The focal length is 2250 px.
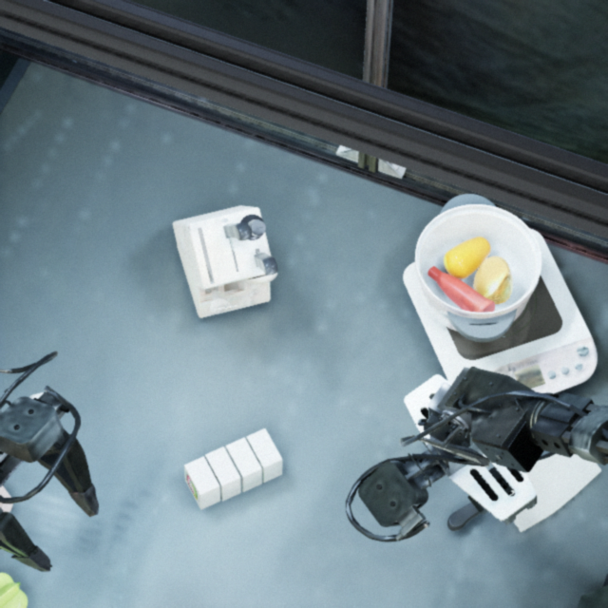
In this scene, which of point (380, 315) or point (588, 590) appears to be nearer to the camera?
point (588, 590)

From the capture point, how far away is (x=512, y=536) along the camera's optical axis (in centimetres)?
217.9

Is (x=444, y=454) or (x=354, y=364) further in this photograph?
(x=354, y=364)

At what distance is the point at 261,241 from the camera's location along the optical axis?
2.198m

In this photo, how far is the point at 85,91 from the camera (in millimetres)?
2427

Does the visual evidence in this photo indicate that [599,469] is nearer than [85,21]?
No

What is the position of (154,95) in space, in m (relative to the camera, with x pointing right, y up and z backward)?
(-0.160, 0.223, -2.403)

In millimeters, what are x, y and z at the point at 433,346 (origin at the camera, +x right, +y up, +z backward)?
(129, -42, -2243)

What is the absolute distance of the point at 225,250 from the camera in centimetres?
219.3

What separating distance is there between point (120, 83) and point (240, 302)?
0.299 meters

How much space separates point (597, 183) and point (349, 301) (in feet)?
4.748

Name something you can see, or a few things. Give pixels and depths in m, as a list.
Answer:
- white block [199,477]: 2.166 m
- white sushi slice [237,451]: 2.179 m

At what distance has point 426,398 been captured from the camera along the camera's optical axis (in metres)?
2.068

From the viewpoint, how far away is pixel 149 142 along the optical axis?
2396mm

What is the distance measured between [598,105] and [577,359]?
263 mm

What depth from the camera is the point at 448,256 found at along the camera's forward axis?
88.81 inches

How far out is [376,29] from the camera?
215.2 cm

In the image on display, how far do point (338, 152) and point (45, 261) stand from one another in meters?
0.327
